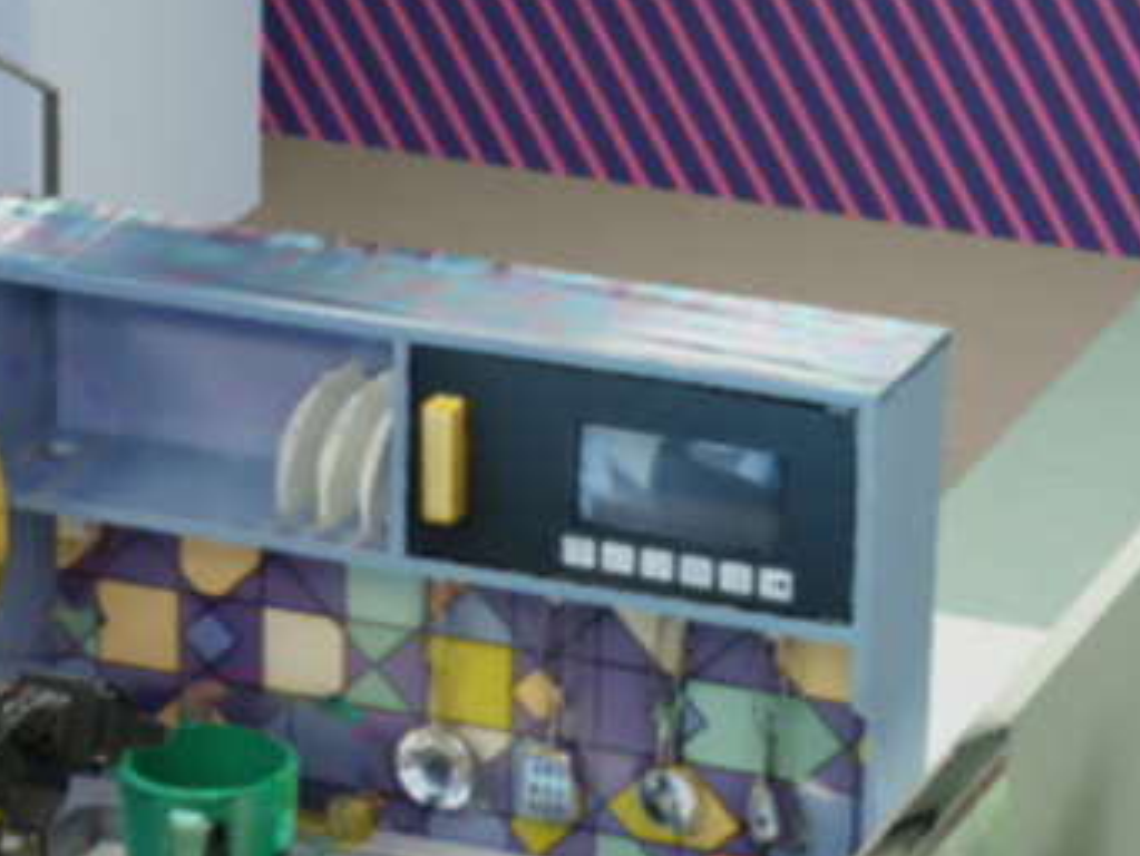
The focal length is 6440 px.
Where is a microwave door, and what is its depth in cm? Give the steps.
Location: (663, 493)
Opposite edges: (411, 451), (855, 517)
Size in the image = √((855 - 411)² + (517 - 451)²) = 449 px
Actual size ≈ 24.4 cm
Distance = focal length × actual size / size in the image = 6440 × 24.4 / 449 = 350.0 cm
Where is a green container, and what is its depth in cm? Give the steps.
Location: (202, 847)
Opposite edges: (123, 837), (294, 837)
Size in the image = 294 - 123 = 171 px
Actual size ≈ 9.3 cm
Distance = focal length × actual size / size in the image = 6440 × 9.3 / 171 = 350.2 cm
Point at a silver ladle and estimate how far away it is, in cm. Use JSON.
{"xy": [670, 787], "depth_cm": 359.2}
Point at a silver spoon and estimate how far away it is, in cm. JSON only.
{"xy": [767, 810], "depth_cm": 356.5}
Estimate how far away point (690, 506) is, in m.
3.426
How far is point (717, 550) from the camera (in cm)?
341.8
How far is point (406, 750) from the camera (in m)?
3.635
